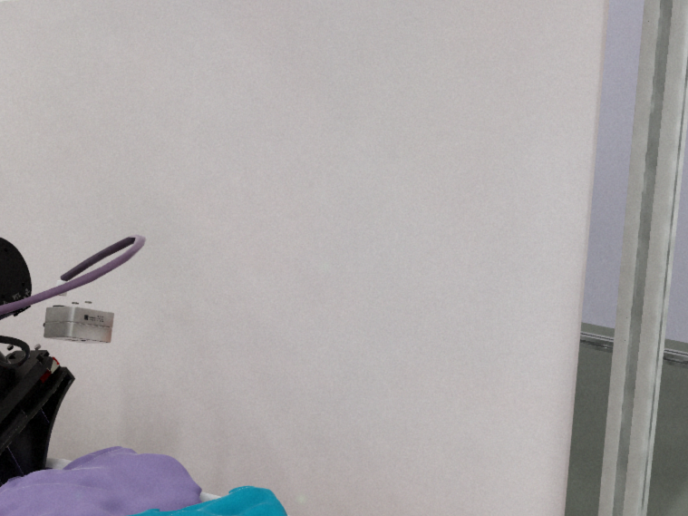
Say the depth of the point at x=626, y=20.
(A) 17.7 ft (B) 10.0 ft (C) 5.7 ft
C
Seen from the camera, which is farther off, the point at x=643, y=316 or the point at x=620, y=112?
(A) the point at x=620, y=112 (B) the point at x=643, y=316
A
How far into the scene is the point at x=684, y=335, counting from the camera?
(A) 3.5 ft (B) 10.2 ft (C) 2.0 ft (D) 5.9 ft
D
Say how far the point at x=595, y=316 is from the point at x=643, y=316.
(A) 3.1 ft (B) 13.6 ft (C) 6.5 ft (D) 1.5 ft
A
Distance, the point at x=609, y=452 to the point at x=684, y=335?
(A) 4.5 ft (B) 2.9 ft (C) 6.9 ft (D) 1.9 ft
B
